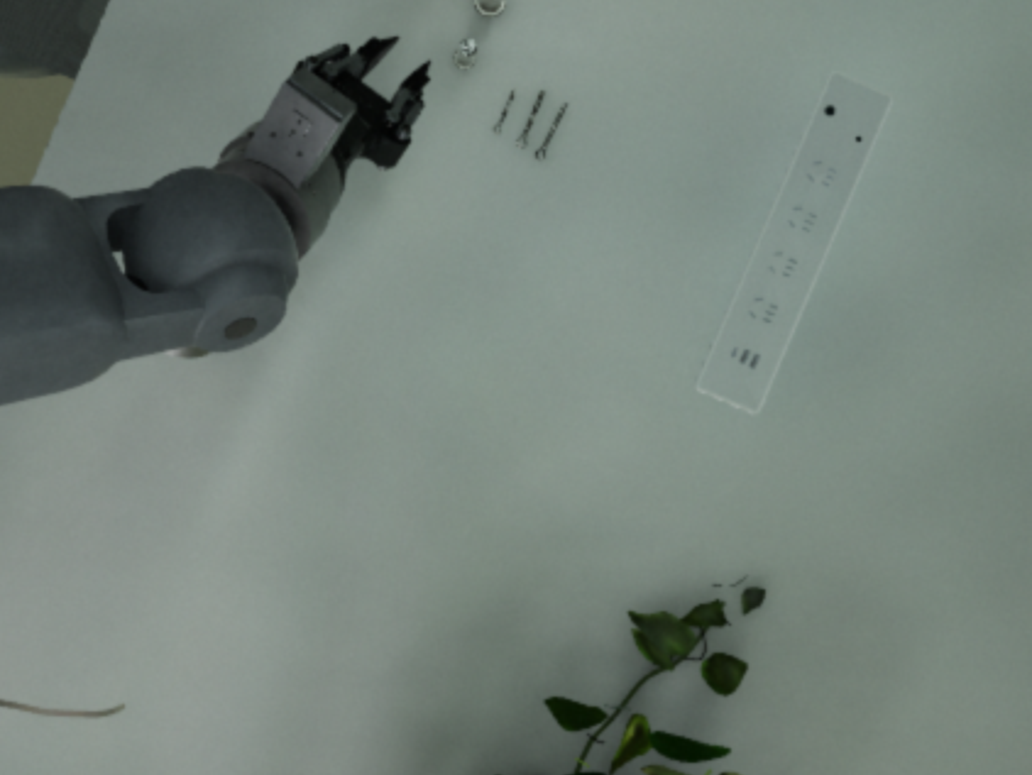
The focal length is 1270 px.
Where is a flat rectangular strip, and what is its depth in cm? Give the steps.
Position in the image: (798, 245)
Endpoints: (725, 400), (863, 81)
Size in pixels = √((863 - 725)² + (400 - 81)²) = 348 px
True size ≈ 29.1 cm
Distance = focal length · true size / size in pixels = 1270 · 29.1 / 348 = 106.2 cm
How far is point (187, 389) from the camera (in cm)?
104.4
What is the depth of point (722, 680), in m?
1.014
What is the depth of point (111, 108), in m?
1.034
